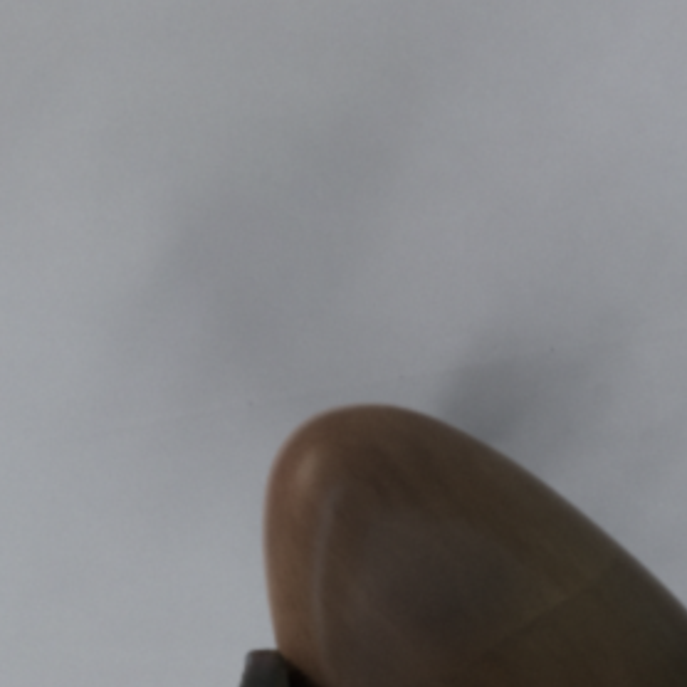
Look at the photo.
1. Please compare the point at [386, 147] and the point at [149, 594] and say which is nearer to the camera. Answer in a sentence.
Between the point at [386, 147] and the point at [149, 594], the one more in the foreground is the point at [149, 594].
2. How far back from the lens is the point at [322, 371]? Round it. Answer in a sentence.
The estimated depth of the point at [322, 371] from the camera is 21 centimeters.
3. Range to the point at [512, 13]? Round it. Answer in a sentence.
From the viewpoint of this photo, the point at [512, 13] is 23 centimeters away.
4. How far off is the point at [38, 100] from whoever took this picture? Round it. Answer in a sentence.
The z-distance from the camera to the point at [38, 100] is 20 centimeters.
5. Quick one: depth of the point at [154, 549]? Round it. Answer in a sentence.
Seen from the camera, the point at [154, 549] lies at a depth of 19 centimeters.
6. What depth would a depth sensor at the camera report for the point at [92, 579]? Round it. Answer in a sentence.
The point at [92, 579] appears at a camera distance of 19 centimeters.
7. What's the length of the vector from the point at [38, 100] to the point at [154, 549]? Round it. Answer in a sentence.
The 3D distance between the point at [38, 100] and the point at [154, 549] comes to 15 centimeters.
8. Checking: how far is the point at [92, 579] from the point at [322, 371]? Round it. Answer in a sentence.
The Euclidean distance from the point at [92, 579] to the point at [322, 371] measures 10 centimeters.
